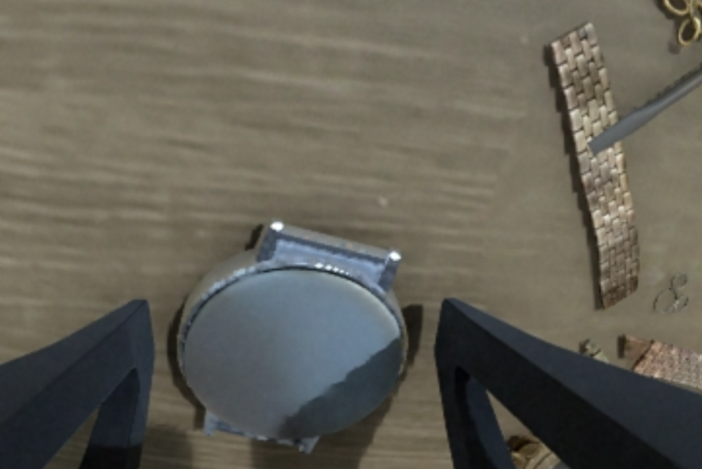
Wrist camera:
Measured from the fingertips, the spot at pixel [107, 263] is 4.1 cm away.
